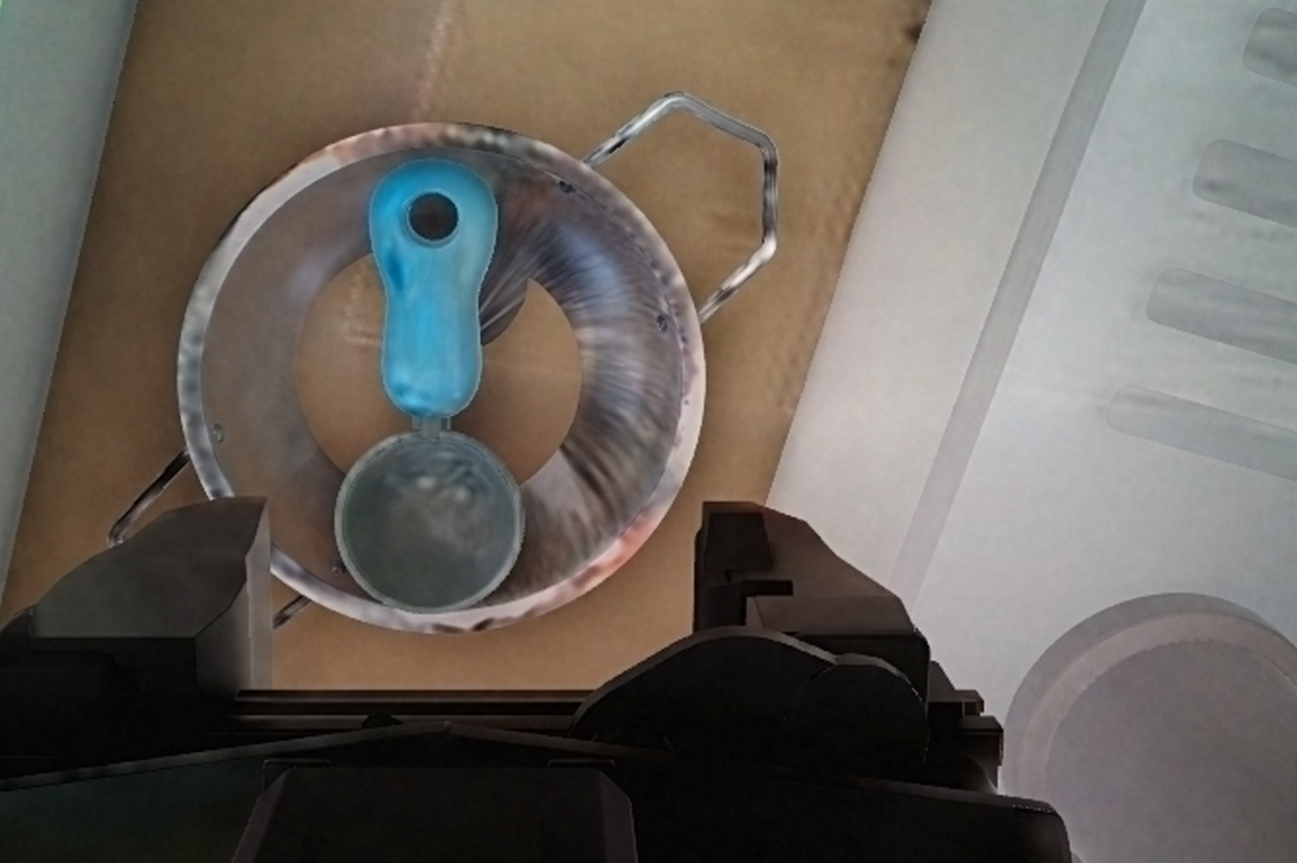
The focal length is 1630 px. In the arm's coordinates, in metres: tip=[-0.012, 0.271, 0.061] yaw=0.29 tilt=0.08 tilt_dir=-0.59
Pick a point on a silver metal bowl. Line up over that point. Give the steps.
Silver metal bowl: at (609, 490)
Going straight down, the gripper lands at: (477, 372)
Error right in the image: about 0.026 m
Error up in the image: about -0.028 m
Image right, in the arm's axes = (cos(yaw), sin(yaw)) = (cos(0.29), sin(0.29)) = (0.958, 0.286)
Image up, in the arm's axes = (-sin(yaw), cos(yaw)) = (-0.286, 0.958)
Move = error right * image right + error up * image up = 0.026 * (0.958, 0.286) + (-0.028) * (-0.286, 0.958) = (0.033, -0.019) m
Target = tip + move = (-0.012, 0.271) + (0.033, -0.019) = (0.021, 0.252) m
Length of the move = sqrt(0.033^2 + (-0.019)^2) = 0.038 m
Lined up before moving (within 0.02 m)? 0.038 >= 0.02, so no
